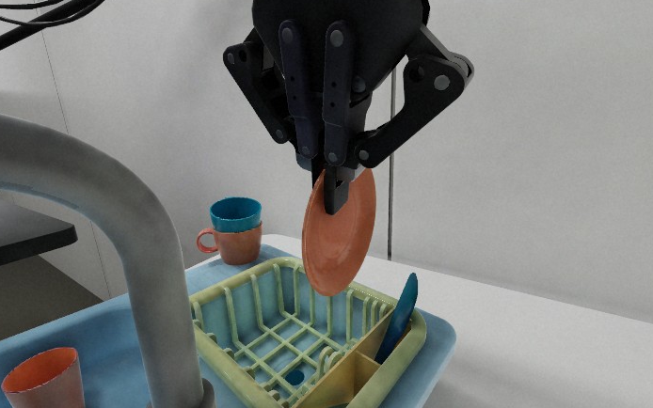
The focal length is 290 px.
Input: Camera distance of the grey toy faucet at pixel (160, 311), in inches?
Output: The distance between the lens and the grey toy faucet at pixel (160, 311) is 3.7 in.
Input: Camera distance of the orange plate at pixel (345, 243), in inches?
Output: The distance between the lens and the orange plate at pixel (345, 243) is 8.5 in.
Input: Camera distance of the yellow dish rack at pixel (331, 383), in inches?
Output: The distance between the lens and the yellow dish rack at pixel (331, 383) is 7.4 in.
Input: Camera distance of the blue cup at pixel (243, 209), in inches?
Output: The distance between the lens and the blue cup at pixel (243, 209) is 14.1 in.
